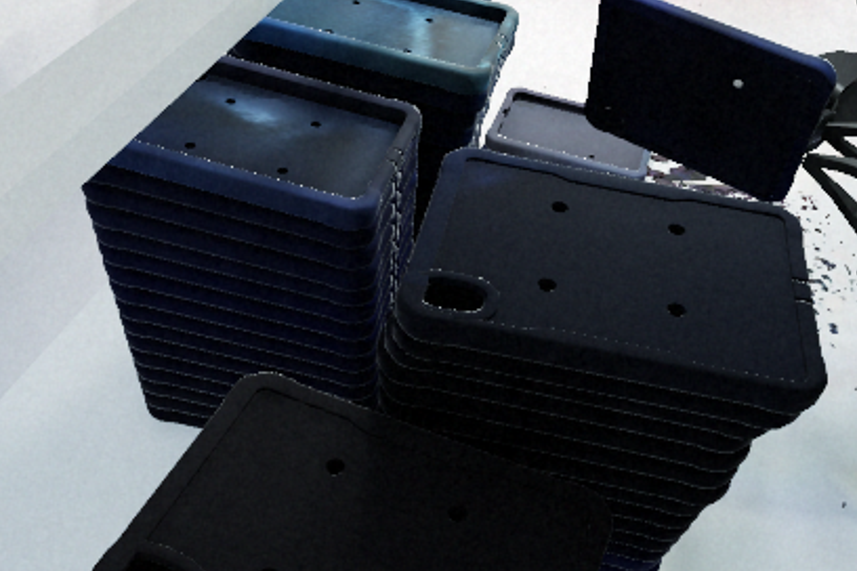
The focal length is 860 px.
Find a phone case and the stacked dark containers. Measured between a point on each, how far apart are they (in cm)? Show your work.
Phone case: pixel (654, 95), depth ≈ 76.5 cm
Stacked dark containers: pixel (141, 294), depth ≈ 62.8 cm
Gap in the image plane ≈ 44.4 cm
Depth gap = 76.5 - 62.8 = 13.7 cm
Total distance = √(gap in the image plane² + depth gap²) = √(44.4² + 13.7²) = 46.5 cm
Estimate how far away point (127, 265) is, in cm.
60.7
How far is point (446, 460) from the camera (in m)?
0.427
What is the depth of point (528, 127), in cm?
111.5
